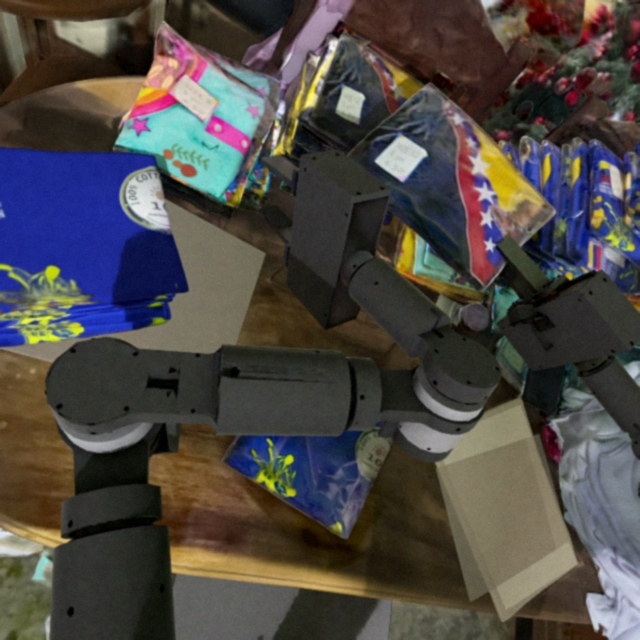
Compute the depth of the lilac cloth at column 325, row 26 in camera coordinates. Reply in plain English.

Its depth is about 0.721 metres.

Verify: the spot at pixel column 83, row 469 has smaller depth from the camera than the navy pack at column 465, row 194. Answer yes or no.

yes

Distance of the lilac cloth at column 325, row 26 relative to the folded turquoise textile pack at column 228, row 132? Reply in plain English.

About 0.271 metres, straight-line.

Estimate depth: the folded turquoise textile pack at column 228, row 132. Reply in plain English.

It's roughly 0.623 metres from the lens.

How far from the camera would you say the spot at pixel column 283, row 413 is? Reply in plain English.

It's 0.310 metres away.

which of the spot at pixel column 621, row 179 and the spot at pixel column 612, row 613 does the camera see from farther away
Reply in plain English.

The spot at pixel column 612, row 613, it's more distant.

